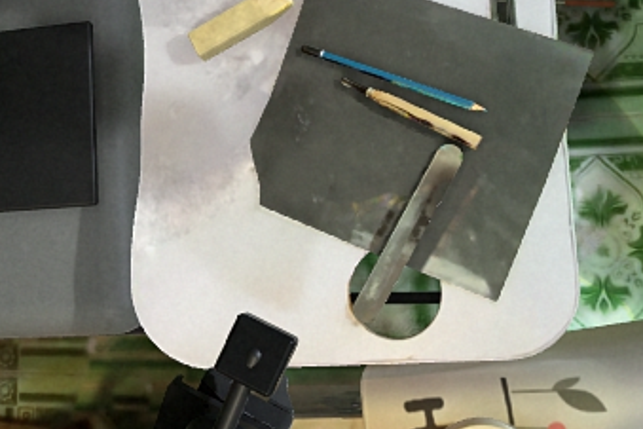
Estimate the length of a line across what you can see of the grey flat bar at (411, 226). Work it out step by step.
Physical span: about 17.7 cm
Endpoints: (360, 320), (455, 146)
Apparent span = sqrt((455 - 360)^2 + (320 - 146)^2) = 198 px
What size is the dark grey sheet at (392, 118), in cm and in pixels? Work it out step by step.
Physical span: about 25.9 cm
Endpoints: (278, 75), (547, 177)
Apparent span = sqrt((547 - 278)^2 + (177 - 75)^2) = 288 px
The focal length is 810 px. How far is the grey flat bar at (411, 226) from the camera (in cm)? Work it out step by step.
Depth = focal length * physical span / apparent span = 810 * 17.7 / 198 = 72.4 cm
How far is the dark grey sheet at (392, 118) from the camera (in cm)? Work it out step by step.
Depth = focal length * physical span / apparent span = 810 * 25.9 / 288 = 72.8 cm
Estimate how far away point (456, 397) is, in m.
0.732
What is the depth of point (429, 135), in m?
0.734
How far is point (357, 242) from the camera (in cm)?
74.0
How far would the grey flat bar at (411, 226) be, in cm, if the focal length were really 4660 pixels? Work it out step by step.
Depth = focal length * physical span / apparent span = 4660 * 17.7 / 198 = 416.6 cm
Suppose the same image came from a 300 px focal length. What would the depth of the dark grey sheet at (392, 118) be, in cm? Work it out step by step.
Depth = focal length * physical span / apparent span = 300 * 25.9 / 288 = 27.0 cm
